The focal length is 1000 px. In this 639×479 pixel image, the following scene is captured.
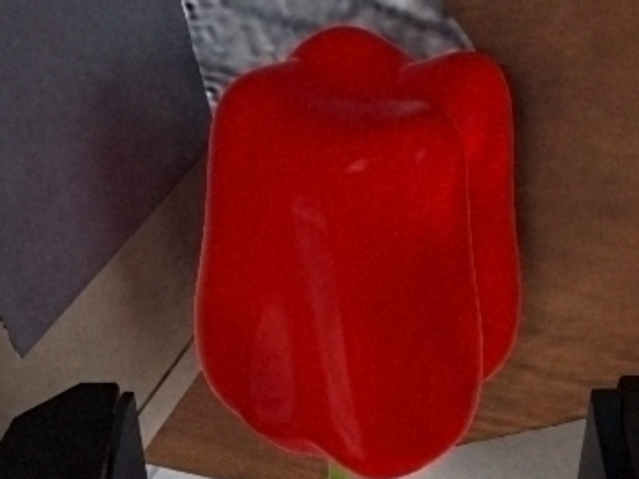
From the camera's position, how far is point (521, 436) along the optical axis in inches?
7.84

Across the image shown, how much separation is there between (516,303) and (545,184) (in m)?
0.020

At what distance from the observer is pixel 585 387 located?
0.602 ft

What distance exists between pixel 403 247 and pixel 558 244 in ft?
0.156

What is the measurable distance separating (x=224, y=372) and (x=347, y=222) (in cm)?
3.8

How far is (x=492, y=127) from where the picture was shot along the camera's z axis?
0.135 meters

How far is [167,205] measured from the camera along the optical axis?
171 millimetres

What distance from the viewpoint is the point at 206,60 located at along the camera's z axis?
0.171 meters

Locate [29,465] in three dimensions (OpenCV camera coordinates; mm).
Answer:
(-29, 23, 104)

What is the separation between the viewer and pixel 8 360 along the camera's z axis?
14.1 centimetres

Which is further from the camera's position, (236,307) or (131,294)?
(131,294)

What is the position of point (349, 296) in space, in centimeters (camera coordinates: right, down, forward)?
(0.4, 0.7, 13.1)

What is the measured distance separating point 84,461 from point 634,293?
0.099m

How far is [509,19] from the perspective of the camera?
0.468ft

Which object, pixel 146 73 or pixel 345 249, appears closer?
pixel 345 249

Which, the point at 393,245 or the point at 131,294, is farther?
the point at 131,294

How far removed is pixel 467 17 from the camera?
0.477 ft
